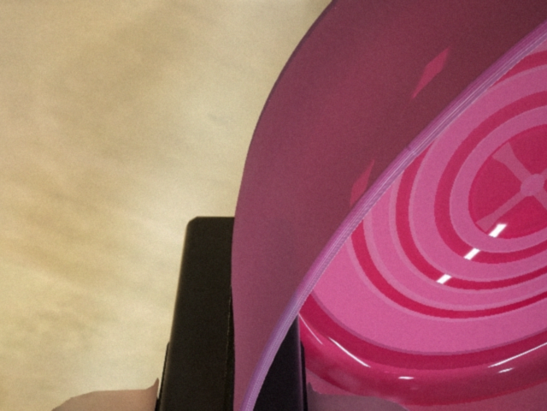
Query: camera to the surface at <149, 186> distance pls
Report lengths in millimetres.
Result: Around 188 mm
Query: How far is the surface at <249, 96> from where the picture was taken? Report lengths in millimetres.
Result: Around 181 mm
Query: What's the distance from my viewpoint to the surface at <87, 350>? Report lengths in millimetres.
Result: Around 214 mm
Query: How far does the camera sit from the surface at <77, 49>? Report lengths in millimetres.
Result: Around 163 mm
Query: Could you estimate how far the surface at <128, 272> is from the camera? Report lengths in millimetres.
Result: Around 202 mm
Query: Is it the case that the surface at <174, 195> lies farther from the camera than the surface at <166, 393>? Reply YES or NO.
Result: YES
Query: Could you work out the distance between the surface at <166, 393> and the surface at <249, 96>? Report lengths in millimetres.
Result: Around 123 mm
